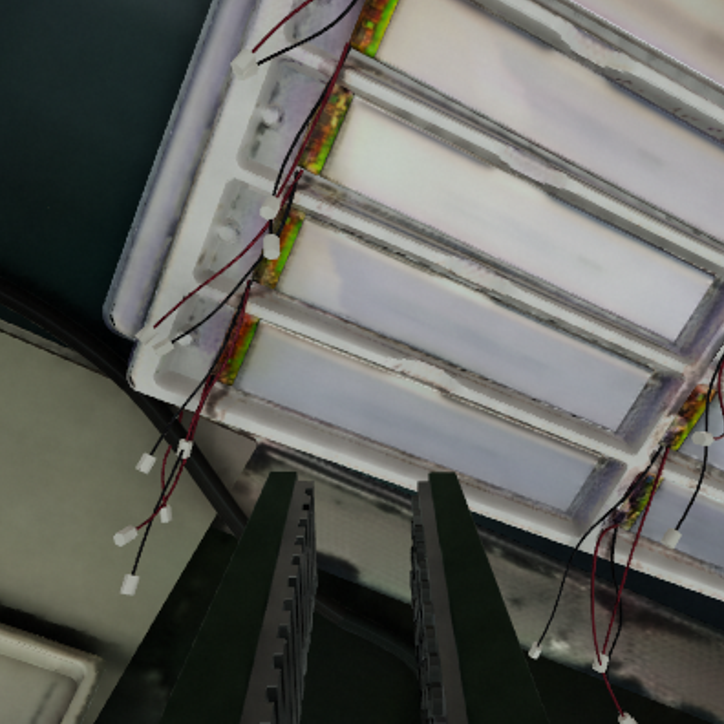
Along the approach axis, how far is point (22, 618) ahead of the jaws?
9.2 cm
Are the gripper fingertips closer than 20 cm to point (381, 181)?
Yep
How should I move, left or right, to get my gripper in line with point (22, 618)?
Left
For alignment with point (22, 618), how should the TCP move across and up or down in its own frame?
Left 12.9 cm, down 10.4 cm
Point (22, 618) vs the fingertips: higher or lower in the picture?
Lower
